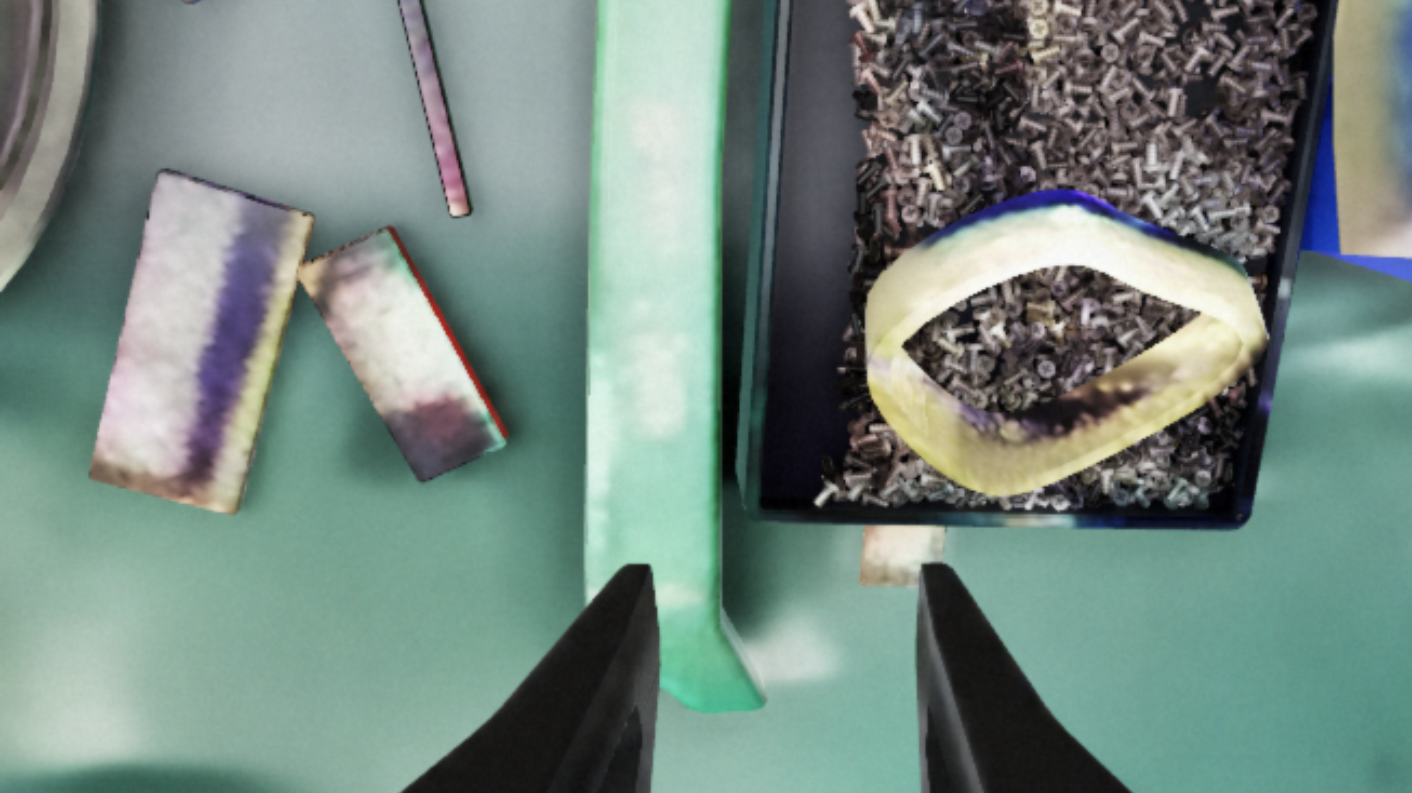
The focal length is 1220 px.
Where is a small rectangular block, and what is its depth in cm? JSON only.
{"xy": [355, 279], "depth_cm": 22.6}
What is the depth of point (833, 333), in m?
0.233
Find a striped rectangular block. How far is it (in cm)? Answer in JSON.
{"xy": [200, 238], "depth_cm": 22.3}
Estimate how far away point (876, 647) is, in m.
0.272
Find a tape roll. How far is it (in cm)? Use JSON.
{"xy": [1004, 465], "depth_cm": 22.6}
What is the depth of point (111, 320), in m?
0.228
